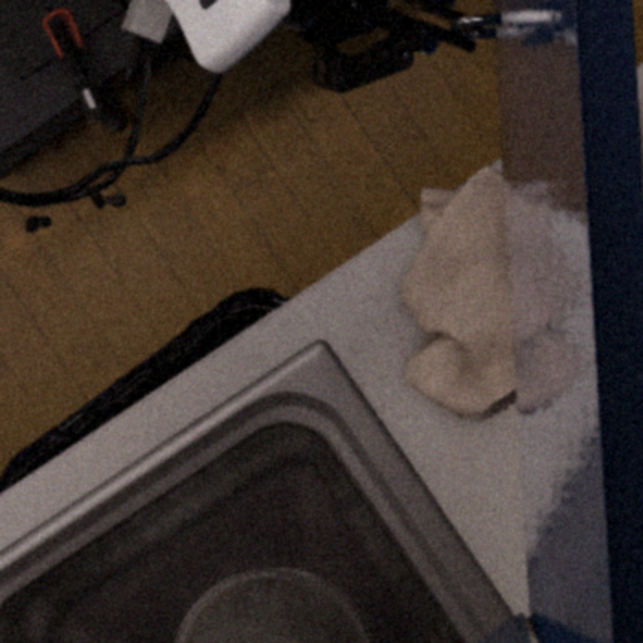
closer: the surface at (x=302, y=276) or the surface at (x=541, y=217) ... surface at (x=541, y=217)
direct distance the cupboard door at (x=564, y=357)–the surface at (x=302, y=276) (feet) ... 6.8
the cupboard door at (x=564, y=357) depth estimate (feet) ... 3.3
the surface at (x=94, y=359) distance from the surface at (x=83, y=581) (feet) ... 2.5
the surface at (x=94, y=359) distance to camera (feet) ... 10.2
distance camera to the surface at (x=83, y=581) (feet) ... 7.8
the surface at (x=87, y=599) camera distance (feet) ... 7.8
